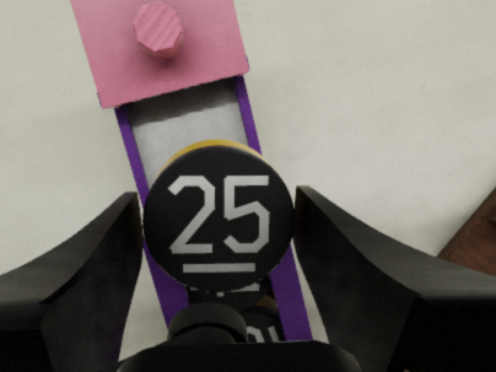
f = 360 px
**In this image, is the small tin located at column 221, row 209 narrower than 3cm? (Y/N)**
N.

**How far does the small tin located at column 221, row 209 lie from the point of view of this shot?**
4.5in.

